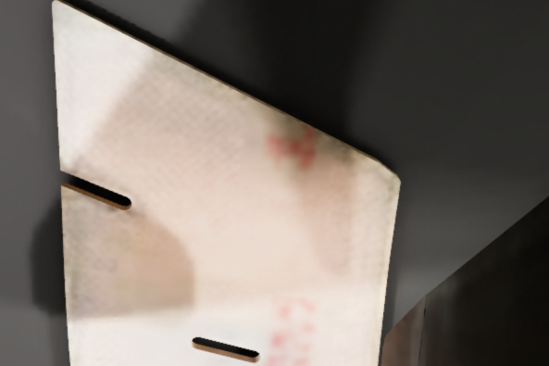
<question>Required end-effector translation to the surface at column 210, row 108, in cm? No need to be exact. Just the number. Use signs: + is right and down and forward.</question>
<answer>[1, -2, 2]</answer>
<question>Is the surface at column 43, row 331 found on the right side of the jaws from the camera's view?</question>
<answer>No.</answer>
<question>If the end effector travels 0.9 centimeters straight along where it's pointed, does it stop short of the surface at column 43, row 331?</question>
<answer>Yes.</answer>
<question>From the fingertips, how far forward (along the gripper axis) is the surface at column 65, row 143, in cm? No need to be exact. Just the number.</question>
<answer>2</answer>
